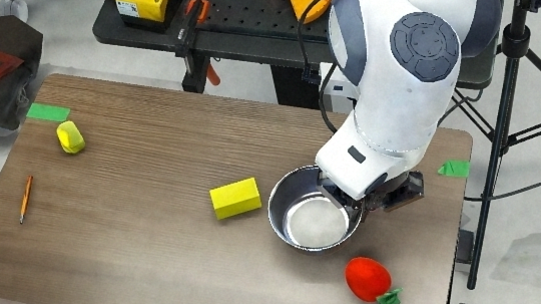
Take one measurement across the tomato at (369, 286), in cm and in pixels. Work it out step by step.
Real size ≈ 4.7 cm
Edge pixels: (358, 298), (386, 270)
Size in the image = √((386 - 358)² + (298 - 270)²) = 40 px
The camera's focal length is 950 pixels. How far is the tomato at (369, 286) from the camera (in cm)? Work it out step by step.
Distance = focal length · real size / size in the image = 950 · 4.7 / 40 = 111.6 cm
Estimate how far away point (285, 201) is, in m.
1.228
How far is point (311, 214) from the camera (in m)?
1.229
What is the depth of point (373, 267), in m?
1.137
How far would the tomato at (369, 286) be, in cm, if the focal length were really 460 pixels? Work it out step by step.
Distance = focal length · real size / size in the image = 460 · 4.7 / 40 = 54.0 cm
